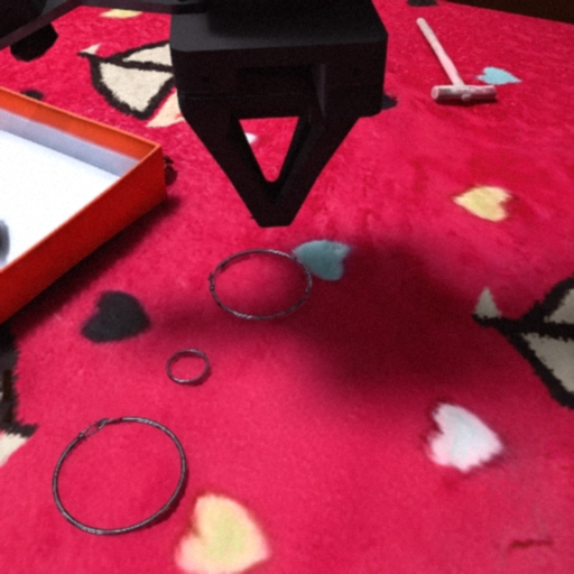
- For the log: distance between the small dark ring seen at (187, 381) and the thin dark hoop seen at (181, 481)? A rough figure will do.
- About 0.05 m
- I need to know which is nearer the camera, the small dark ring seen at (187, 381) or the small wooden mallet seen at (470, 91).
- The small dark ring
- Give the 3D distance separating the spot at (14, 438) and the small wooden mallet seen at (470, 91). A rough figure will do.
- About 0.36 m
